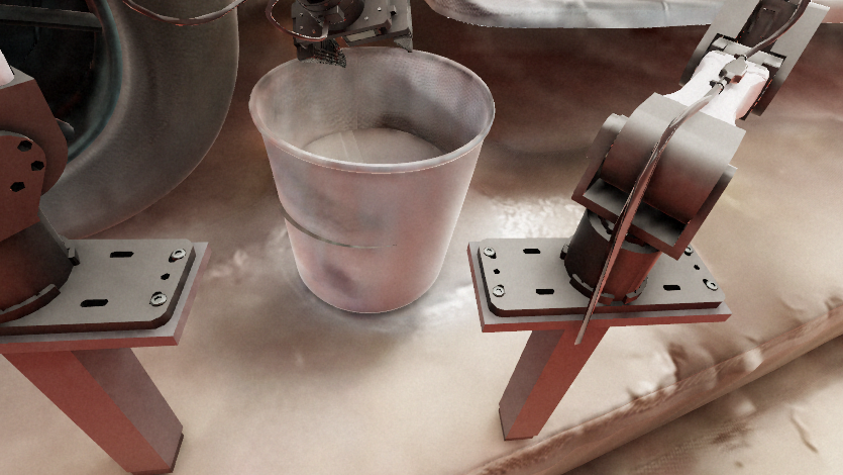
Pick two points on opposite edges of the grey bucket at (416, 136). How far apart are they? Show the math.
Actual size ≈ 38.7 cm
Edge pixels: (355, 47), (423, 294)
Apparent size = sqrt((423 - 355)^2 + (294 - 47)^2) = 256 px
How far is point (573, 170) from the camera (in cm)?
101.7
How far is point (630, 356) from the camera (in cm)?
67.2
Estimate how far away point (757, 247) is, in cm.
90.1
